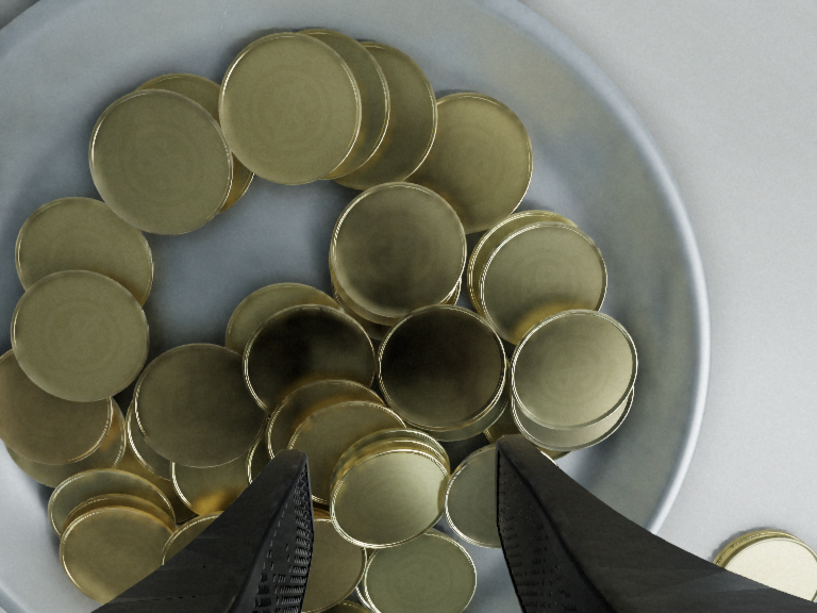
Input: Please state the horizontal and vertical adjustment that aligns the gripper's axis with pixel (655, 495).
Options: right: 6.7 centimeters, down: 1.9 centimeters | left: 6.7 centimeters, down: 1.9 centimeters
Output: right: 6.7 centimeters, down: 1.9 centimeters
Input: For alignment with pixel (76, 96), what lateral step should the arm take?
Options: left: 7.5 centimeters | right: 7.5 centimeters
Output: left: 7.5 centimeters
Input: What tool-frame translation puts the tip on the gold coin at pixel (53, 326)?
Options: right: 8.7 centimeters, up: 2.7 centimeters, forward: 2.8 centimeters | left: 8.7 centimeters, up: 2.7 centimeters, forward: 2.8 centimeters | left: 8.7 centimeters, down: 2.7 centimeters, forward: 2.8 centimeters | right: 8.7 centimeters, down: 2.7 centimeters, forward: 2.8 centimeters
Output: left: 8.7 centimeters, up: 2.7 centimeters, forward: 2.8 centimeters
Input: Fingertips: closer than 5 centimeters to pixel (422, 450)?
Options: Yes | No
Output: Yes
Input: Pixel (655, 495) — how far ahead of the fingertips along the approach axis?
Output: 1.5 centimeters
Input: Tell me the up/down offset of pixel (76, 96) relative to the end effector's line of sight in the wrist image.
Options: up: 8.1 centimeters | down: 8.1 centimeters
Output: up: 8.1 centimeters
